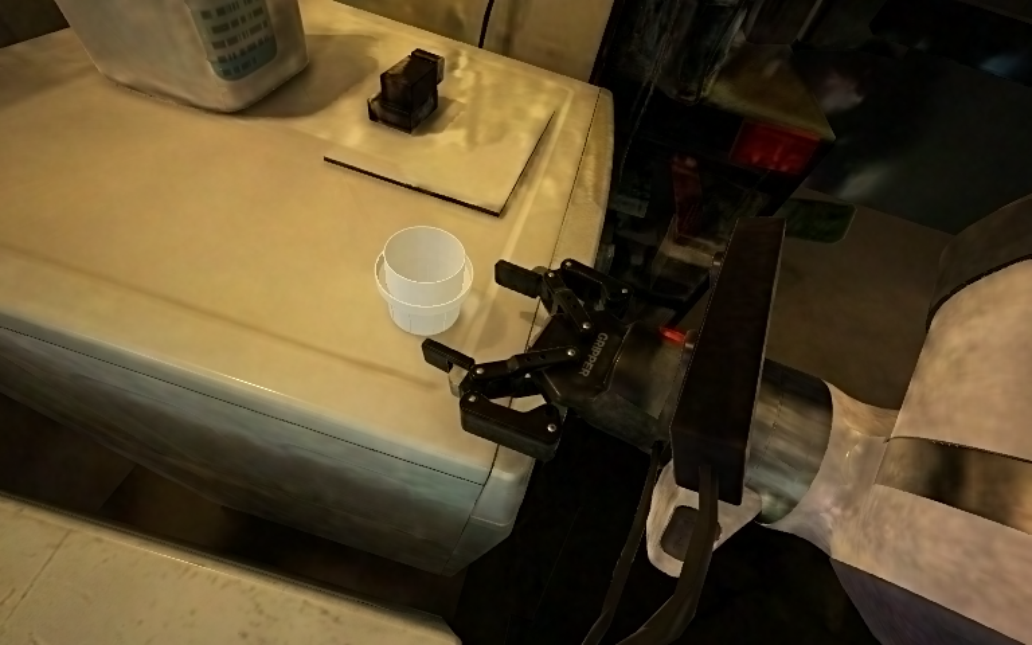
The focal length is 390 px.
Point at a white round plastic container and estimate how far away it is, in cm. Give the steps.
Pixel: (411, 261)
Edges: (403, 230), (448, 327)
Size in pixels = √((448 − 403)² + (327 − 230)²) = 107 px
Real size ≈ 8.2 cm
Distance = focal length × real size ÷ size in pixels = 390 × 8.2 ÷ 107 = 29.9 cm
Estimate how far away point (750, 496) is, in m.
0.191
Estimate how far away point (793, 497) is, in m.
0.184
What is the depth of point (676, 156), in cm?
108.7
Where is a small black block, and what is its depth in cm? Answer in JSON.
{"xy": [407, 92], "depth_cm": 45.2}
